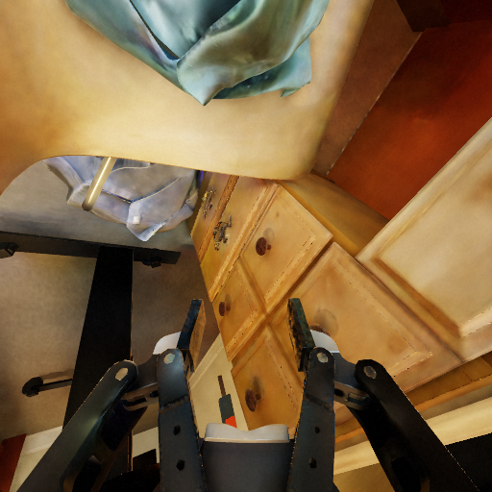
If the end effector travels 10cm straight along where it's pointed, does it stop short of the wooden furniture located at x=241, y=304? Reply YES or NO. YES
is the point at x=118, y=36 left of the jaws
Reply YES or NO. YES
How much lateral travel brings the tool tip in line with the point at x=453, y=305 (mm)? 159mm to the right
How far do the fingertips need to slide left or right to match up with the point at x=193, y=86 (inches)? 2.1in to the left
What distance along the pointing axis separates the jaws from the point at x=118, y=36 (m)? around 0.140m
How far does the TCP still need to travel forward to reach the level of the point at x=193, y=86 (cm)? around 14.2cm
